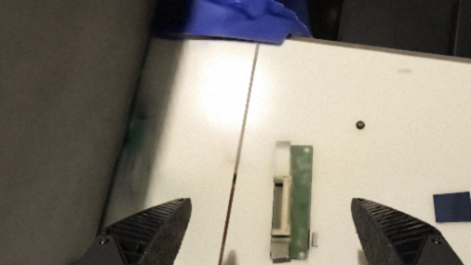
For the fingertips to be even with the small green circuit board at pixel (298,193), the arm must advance 5.0 cm.
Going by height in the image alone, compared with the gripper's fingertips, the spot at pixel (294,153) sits higher.
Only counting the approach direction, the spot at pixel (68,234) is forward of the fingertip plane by 1.0 cm.
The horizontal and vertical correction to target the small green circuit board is 2.1 cm to the right and 3.1 cm down.
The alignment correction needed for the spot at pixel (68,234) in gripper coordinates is 14.6 cm to the left and 4.3 cm down.
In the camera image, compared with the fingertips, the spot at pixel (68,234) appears lower.
